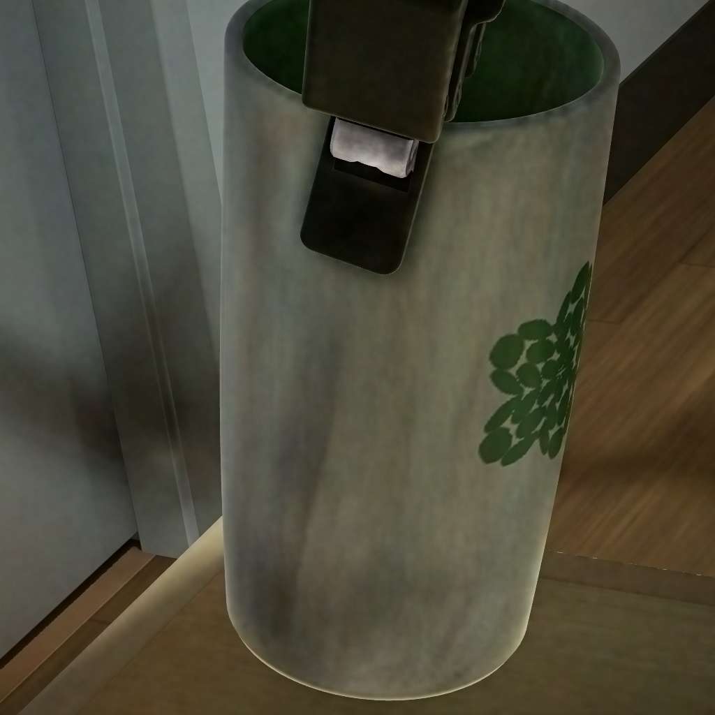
range to the spot at pixel (116, 659)	75.6 centimeters
distance camera to the spot at pixel (97, 309)	221.5 centimeters
measured depth of the spot at pixel (548, 126)	58.4 centimeters
depth order the spot at pixel (556, 207) vs the spot at pixel (706, 417) - farther	the spot at pixel (706, 417)
the spot at pixel (503, 632) distance to camera	66.0 centimeters
